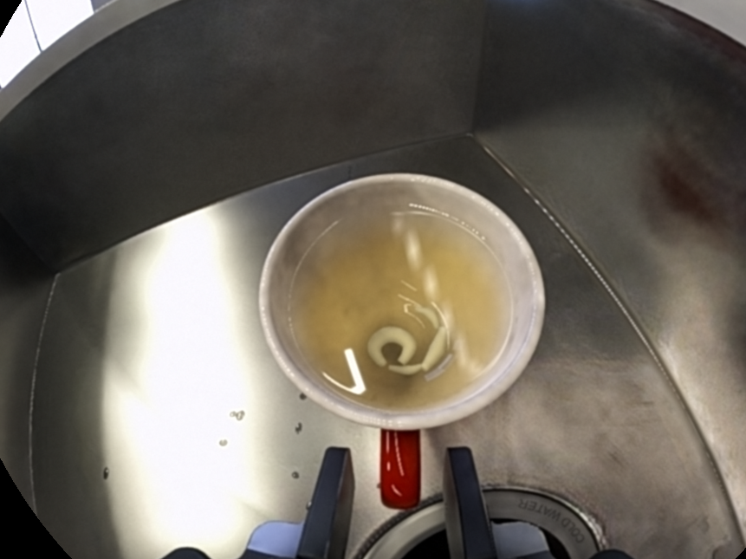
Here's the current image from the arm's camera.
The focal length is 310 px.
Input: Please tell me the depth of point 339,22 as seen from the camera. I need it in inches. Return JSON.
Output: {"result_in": 5.9}
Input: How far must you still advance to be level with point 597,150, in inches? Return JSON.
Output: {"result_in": 3.1}
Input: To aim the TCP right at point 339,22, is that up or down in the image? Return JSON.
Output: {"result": "up"}
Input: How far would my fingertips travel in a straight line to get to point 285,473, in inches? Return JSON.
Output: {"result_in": 2.8}
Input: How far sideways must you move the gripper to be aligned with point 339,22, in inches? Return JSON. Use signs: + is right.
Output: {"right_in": -1.5}
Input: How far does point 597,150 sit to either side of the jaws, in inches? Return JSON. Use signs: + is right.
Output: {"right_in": 4.0}
